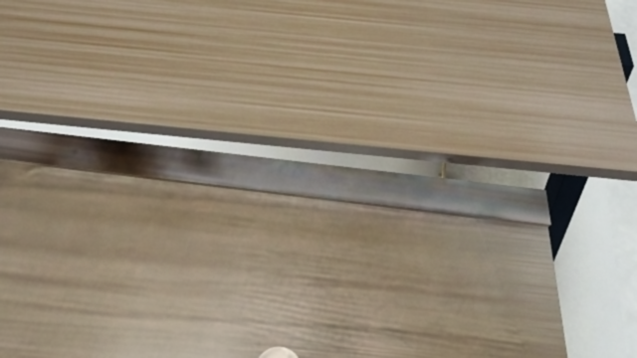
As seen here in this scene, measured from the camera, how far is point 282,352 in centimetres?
27.6

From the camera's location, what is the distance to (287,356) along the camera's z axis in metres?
0.275
